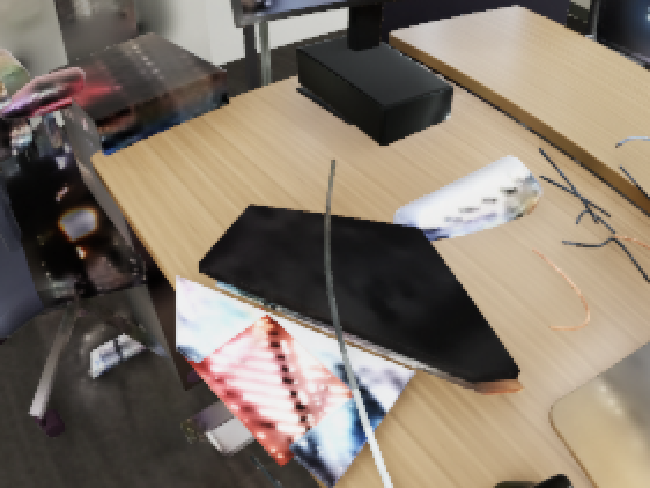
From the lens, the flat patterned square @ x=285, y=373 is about 495 mm away.
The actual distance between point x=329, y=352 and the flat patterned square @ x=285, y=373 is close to 49 mm.
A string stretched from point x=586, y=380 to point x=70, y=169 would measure 1104 mm.
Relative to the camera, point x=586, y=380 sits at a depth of 505 mm.
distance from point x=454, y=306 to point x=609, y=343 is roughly 197 mm
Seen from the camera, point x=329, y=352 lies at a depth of 514 mm.
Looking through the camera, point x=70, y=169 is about 1123 mm away.
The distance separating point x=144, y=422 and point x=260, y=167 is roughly 804 mm.
